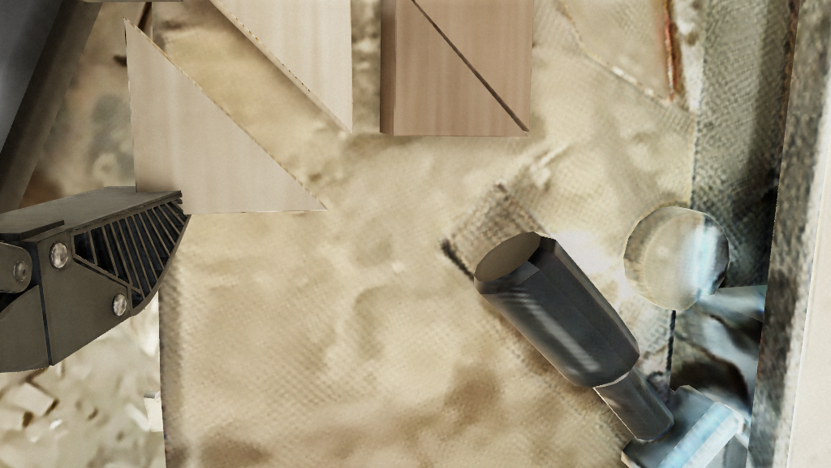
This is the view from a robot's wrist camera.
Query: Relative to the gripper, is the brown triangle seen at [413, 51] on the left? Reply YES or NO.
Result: NO
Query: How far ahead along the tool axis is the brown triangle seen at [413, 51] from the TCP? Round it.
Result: about 0.05 m
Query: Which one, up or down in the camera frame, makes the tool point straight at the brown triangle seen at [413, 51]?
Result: up
